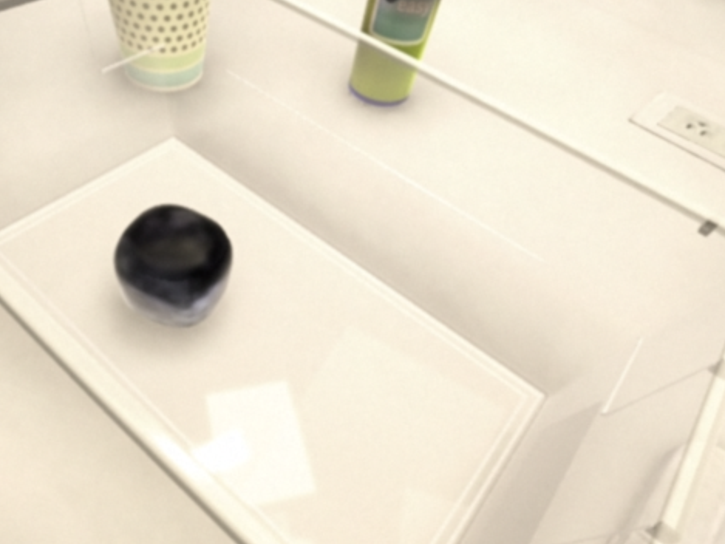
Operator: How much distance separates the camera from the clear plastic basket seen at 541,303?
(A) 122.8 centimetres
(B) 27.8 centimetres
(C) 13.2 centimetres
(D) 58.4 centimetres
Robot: B
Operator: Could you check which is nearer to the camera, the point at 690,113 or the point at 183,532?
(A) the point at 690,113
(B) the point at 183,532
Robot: B
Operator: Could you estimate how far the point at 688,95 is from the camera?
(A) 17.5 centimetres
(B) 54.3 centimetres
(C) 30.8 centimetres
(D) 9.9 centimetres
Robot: B
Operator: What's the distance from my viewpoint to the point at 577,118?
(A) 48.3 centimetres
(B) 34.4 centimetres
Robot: A
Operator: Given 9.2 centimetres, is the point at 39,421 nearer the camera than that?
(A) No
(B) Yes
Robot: A
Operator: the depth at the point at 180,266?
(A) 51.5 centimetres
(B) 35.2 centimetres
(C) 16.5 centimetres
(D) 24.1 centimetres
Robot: D
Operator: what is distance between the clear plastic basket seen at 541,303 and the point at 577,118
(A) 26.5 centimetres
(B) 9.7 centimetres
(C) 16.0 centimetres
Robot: A
